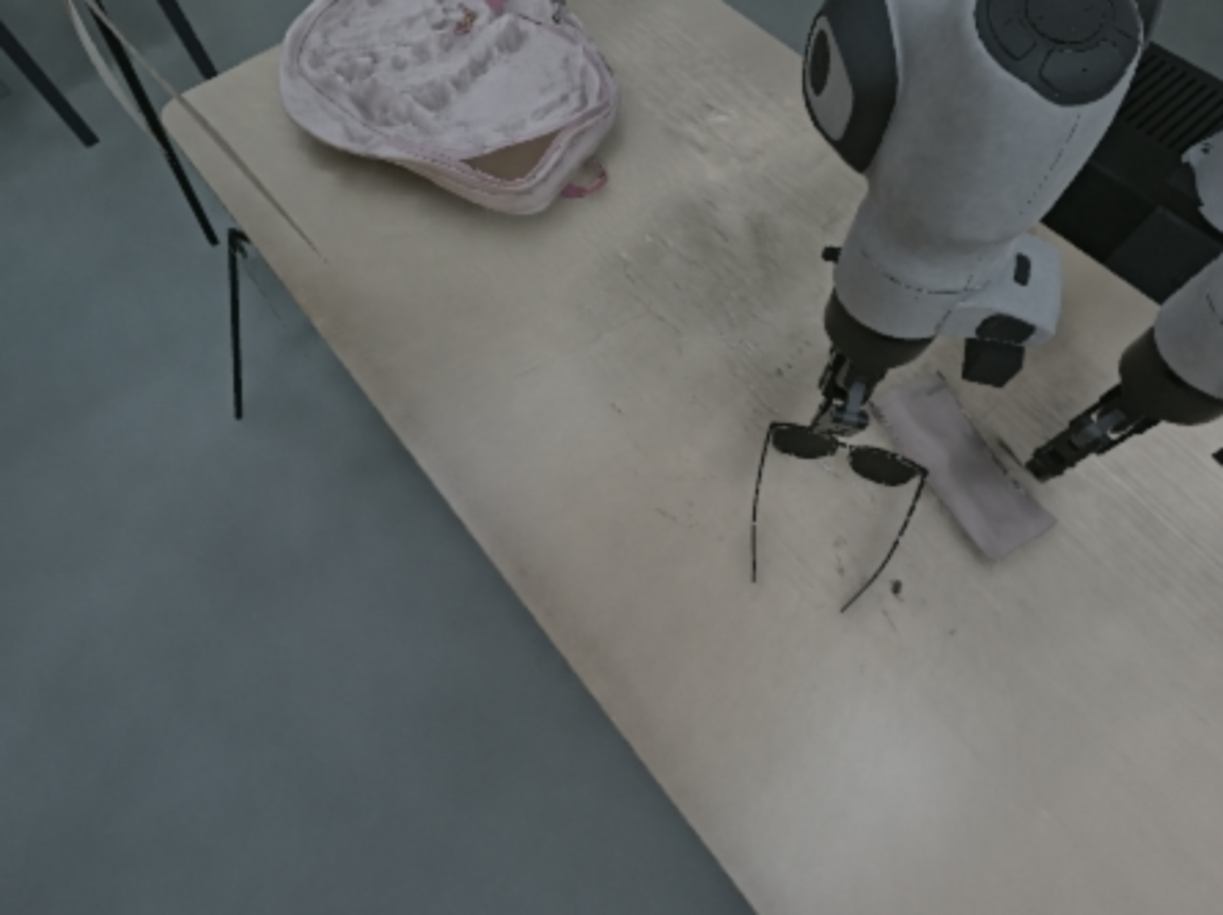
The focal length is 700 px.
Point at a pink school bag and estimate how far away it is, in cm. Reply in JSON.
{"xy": [496, 61], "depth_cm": 86.6}
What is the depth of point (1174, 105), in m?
0.969
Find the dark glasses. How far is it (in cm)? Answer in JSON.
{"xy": [867, 457], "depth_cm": 66.1}
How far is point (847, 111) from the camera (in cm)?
37.1
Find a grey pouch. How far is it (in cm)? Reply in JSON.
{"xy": [1010, 512], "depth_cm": 65.4}
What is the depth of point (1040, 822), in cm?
56.9
